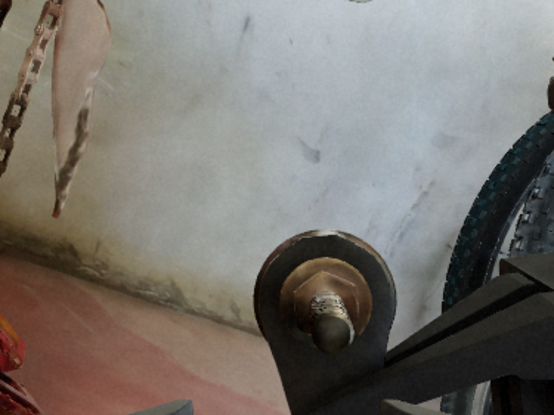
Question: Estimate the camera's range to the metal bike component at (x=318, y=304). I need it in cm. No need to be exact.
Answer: 16 centimetres

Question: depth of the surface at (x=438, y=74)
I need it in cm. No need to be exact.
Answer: 110 centimetres

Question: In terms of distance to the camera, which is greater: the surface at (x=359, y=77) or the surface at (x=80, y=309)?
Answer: the surface at (x=359, y=77)

